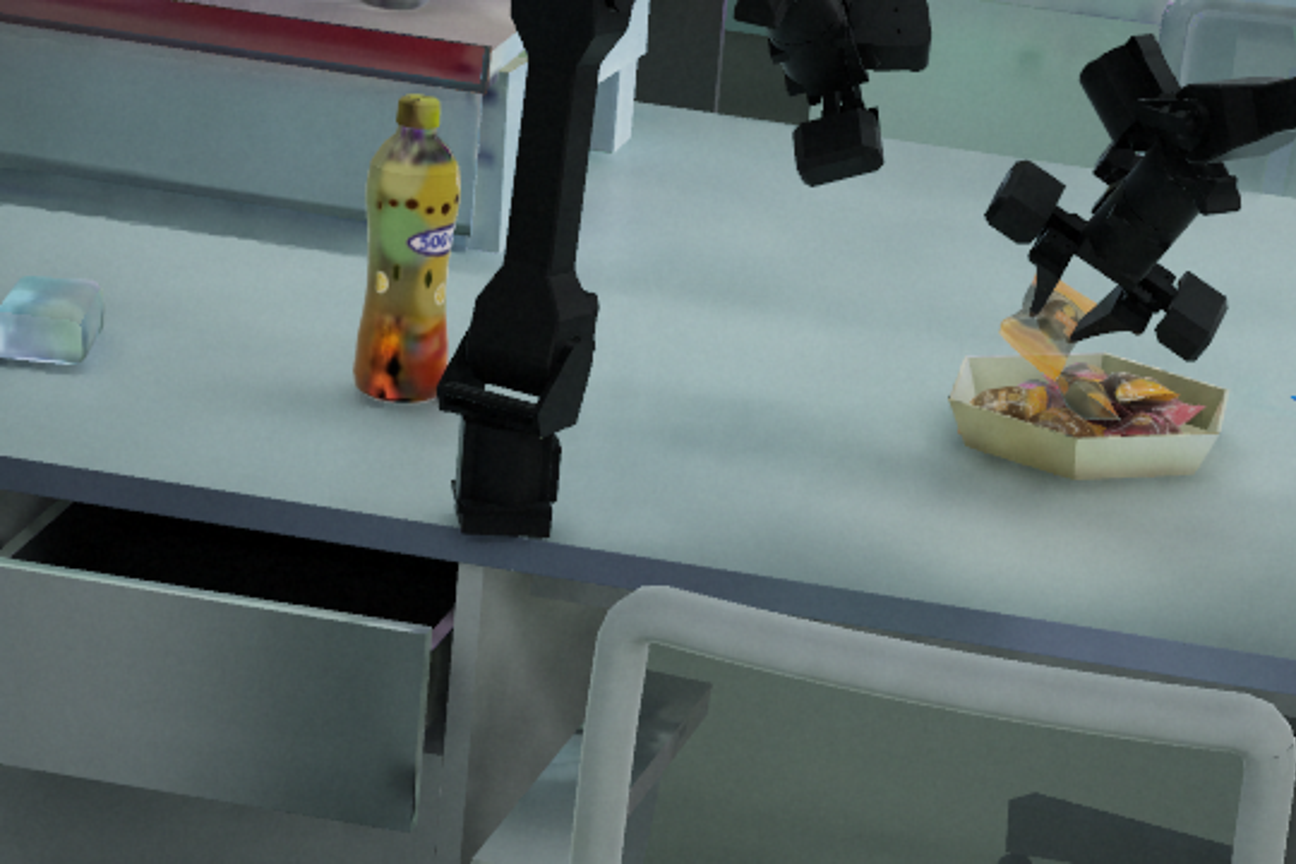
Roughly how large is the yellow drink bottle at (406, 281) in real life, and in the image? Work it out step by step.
Physical span ≈ 20.1 cm
Endpoints: (398, 402), (417, 129)
Span in pixels = √((417 - 398)² + (402 - 129)²) = 274 px
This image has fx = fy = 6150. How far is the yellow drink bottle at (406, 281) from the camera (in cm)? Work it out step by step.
Depth = focal length × physical span / span in pixels = 6150 × 20.1 / 274 = 451.1 cm
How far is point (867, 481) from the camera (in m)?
4.411
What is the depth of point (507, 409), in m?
4.182
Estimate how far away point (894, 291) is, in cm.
489.0
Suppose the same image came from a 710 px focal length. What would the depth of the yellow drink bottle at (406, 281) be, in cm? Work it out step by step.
Depth = focal length × physical span / span in pixels = 710 × 20.1 / 274 = 52.1 cm
